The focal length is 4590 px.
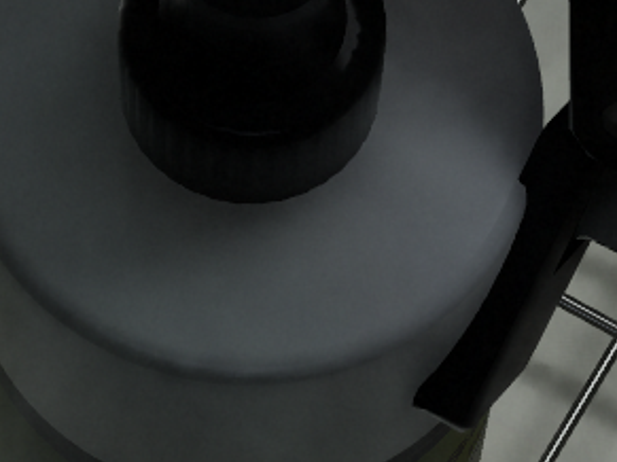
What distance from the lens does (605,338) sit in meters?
0.94

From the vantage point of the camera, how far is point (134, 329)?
46.8cm

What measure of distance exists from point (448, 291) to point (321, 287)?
0.52 inches

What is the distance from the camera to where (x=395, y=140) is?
18.65 inches

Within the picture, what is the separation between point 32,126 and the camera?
1.557 ft

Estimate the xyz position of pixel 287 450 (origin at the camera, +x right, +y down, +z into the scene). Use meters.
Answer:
(-0.002, 0.023, 0.490)

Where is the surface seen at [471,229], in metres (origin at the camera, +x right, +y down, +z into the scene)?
(0.017, 0.000, 0.473)

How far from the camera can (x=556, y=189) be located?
1.557 ft

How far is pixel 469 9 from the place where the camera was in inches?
18.94

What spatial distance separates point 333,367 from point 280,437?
1.9cm

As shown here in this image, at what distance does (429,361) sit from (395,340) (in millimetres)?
14

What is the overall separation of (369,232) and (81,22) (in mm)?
38

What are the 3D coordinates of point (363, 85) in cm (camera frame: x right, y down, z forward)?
(0.6, -1.5, 45.8)

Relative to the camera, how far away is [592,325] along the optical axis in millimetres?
922

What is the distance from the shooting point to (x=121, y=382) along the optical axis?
1.565 ft

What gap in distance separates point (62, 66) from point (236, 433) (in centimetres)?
4.3

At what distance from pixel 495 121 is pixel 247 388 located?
0.126 ft

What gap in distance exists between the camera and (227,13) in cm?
43.9
